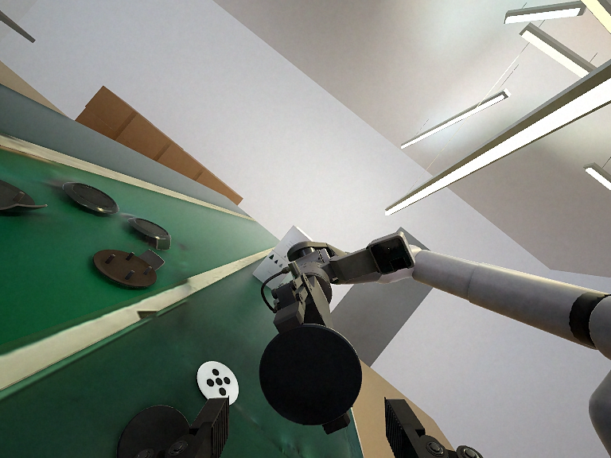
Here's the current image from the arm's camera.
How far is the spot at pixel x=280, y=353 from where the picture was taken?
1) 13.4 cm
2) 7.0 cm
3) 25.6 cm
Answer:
1
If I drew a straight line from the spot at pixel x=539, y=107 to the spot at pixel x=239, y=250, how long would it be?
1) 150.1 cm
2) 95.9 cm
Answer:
2
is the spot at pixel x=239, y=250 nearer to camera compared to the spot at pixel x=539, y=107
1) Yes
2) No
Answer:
2
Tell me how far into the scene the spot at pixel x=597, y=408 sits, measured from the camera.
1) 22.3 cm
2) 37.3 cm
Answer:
1
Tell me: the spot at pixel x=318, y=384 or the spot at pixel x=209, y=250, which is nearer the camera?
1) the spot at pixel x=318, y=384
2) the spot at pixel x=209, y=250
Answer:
1
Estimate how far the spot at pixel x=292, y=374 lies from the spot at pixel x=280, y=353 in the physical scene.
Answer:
1.5 cm.
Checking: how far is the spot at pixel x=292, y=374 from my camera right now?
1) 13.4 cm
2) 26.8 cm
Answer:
1
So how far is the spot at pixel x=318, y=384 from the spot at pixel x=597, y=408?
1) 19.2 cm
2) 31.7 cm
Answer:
2
